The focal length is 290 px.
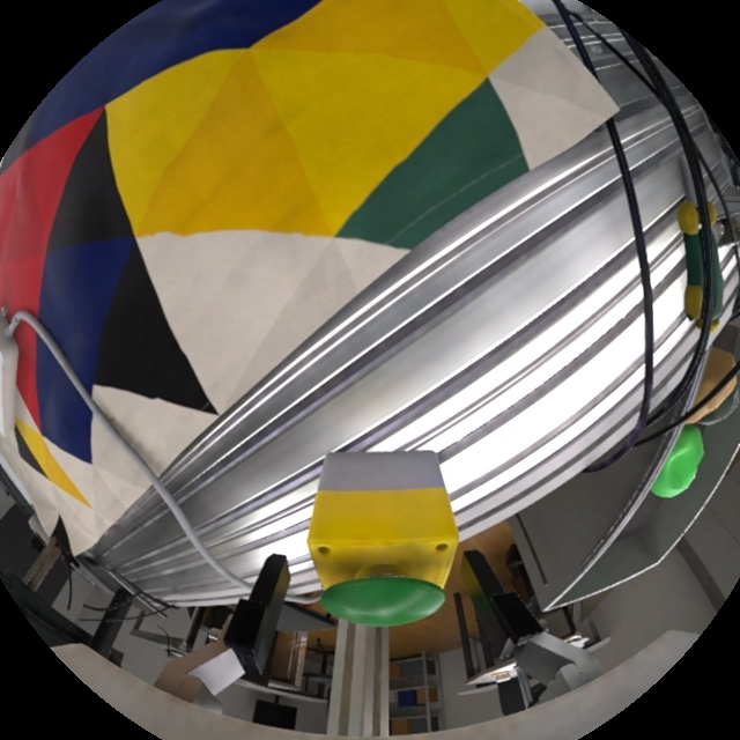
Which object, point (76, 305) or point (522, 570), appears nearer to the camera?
point (76, 305)

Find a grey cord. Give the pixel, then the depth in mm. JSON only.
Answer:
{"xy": [209, 555], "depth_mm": 200}

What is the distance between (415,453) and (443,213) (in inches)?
5.28

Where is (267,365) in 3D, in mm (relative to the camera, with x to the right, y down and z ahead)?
(-56, -2, 152)

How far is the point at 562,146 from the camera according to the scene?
9.8 cm

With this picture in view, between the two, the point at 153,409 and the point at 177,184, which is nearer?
the point at 177,184

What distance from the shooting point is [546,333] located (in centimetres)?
14.5

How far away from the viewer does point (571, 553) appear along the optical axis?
41.2cm

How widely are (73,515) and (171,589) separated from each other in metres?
0.213

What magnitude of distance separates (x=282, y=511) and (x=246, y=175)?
229mm

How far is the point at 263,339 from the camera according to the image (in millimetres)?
147

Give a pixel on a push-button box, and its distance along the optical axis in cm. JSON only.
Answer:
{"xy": [375, 507], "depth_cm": 13.3}

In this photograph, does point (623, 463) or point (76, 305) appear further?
point (623, 463)

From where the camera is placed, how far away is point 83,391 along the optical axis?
158mm

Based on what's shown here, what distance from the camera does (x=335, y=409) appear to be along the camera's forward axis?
16.5 cm

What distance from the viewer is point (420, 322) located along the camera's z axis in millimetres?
155

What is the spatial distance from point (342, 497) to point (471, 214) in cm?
15.6

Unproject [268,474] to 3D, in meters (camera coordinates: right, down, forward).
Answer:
(-0.070, 0.073, 0.186)

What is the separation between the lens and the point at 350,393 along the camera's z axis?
161 mm
